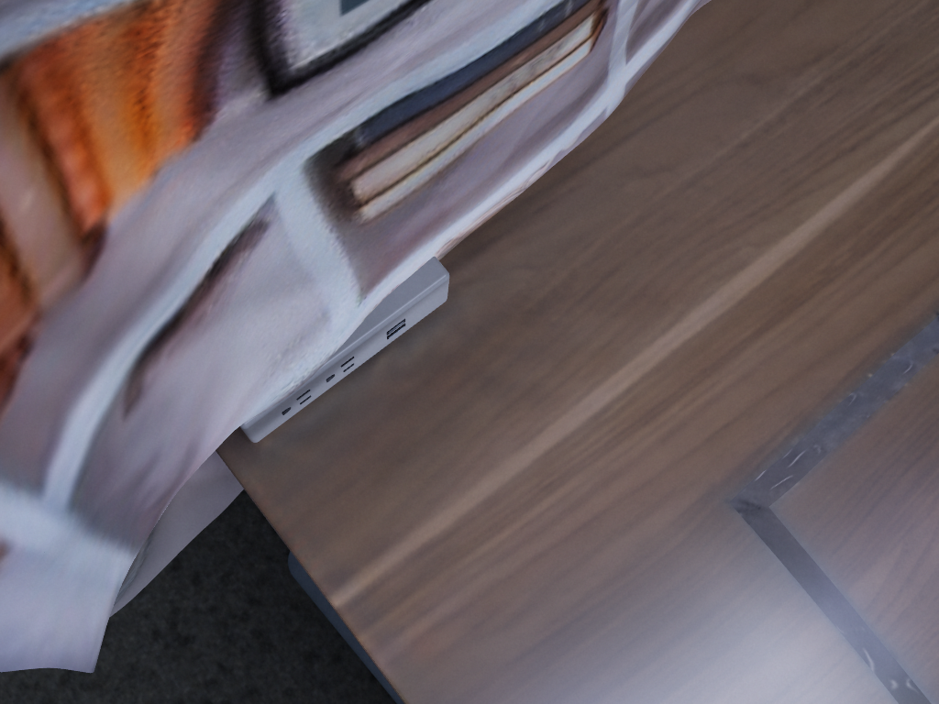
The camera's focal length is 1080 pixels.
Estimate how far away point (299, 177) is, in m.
0.45
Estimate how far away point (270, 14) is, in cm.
32.6
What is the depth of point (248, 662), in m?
1.41
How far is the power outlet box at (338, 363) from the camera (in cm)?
58.6
